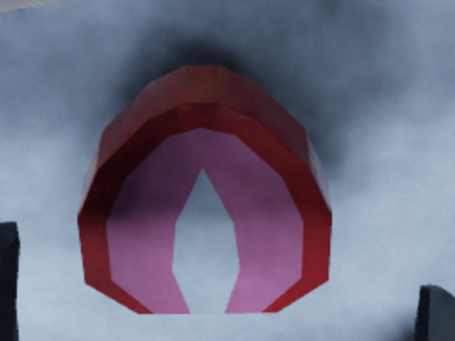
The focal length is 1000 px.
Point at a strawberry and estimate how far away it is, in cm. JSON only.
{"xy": [165, 179], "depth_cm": 15.2}
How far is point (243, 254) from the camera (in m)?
0.160
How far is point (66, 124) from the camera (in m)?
0.171
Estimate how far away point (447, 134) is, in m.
0.171
